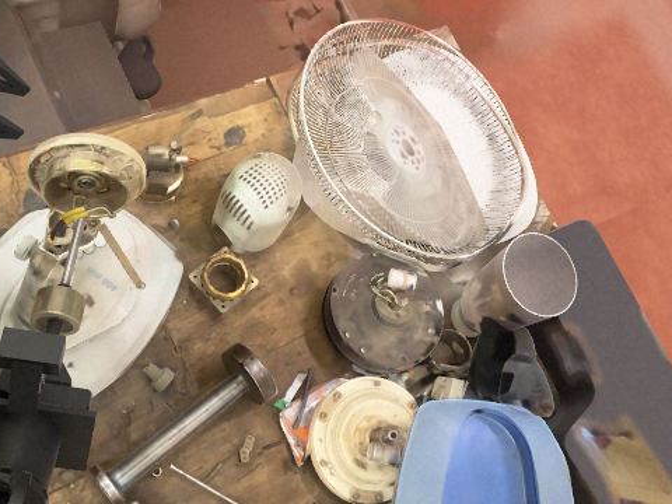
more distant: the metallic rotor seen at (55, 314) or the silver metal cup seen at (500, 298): silver metal cup
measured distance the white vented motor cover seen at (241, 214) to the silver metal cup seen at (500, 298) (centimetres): 36
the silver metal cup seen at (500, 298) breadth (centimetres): 11
